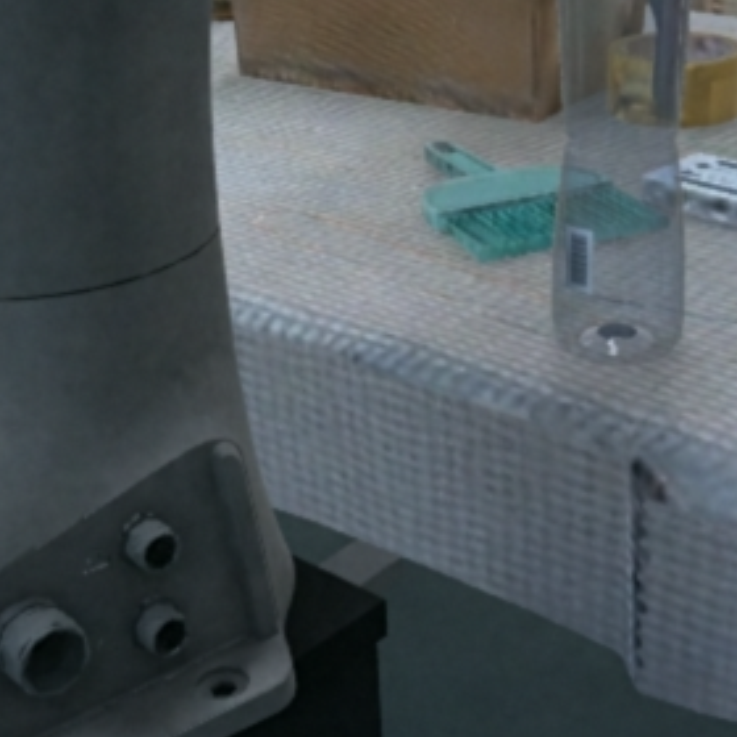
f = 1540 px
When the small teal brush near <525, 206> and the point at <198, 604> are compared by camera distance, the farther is the small teal brush near <525, 206>.
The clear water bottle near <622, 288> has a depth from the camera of seventy-one centimetres.
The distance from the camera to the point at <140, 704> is forty-nine centimetres.
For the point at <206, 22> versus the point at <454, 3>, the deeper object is the point at <454, 3>.
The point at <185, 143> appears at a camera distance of forty-six centimetres.
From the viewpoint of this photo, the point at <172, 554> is forty-seven centimetres away.
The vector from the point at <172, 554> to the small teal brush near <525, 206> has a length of forty-nine centimetres.
